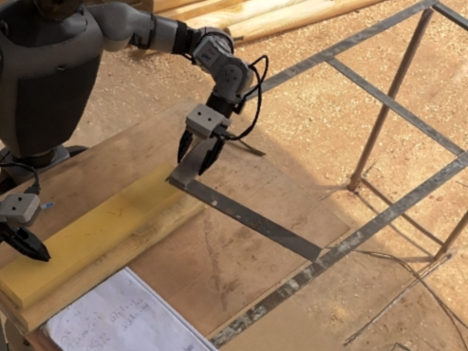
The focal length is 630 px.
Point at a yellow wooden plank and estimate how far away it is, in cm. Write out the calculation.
Position in the image: (30, 278)
Edges: (80, 217), (104, 253)
Size in pixels = √((104 - 80)² + (253 - 217)²) = 43 px
True size ≈ 7.5 cm
Distance = focal length × true size / size in pixels = 630 × 7.5 / 43 = 109.9 cm
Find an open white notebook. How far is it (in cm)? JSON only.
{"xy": [152, 348], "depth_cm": 101.9}
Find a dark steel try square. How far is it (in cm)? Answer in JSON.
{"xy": [205, 195], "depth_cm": 111.8}
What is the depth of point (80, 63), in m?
1.119
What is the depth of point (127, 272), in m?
1.100
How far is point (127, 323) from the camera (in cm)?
103.9
